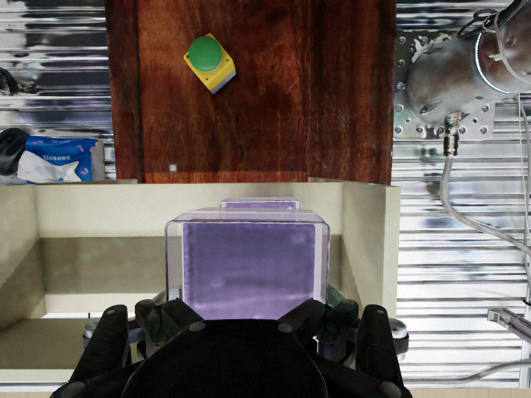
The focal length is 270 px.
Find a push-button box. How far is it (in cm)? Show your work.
Location: (209, 54)
Endpoints: (193, 41), (227, 82)
Size in the image = √((227 − 193)² + (82 − 41)²) = 53 px
True size ≈ 10.1 cm
Distance from the camera = focal length × true size ÷ size in the image = 270 × 10.1 ÷ 53 = 51.5 cm
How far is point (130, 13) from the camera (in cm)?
55.9
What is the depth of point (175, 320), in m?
0.105
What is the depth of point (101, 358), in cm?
10.0
